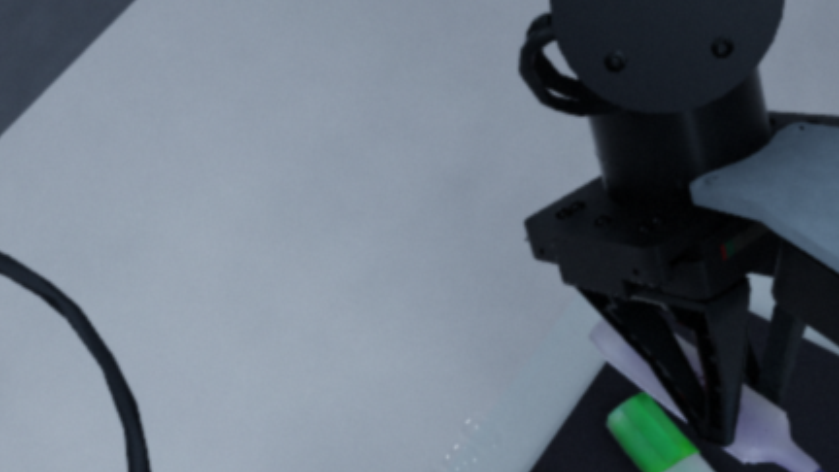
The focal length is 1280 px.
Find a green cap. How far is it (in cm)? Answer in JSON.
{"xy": [647, 443], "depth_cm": 57.0}
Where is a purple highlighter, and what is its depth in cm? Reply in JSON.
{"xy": [762, 428], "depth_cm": 46.5}
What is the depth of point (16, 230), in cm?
72.0
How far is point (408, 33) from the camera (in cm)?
73.7
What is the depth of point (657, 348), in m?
0.459
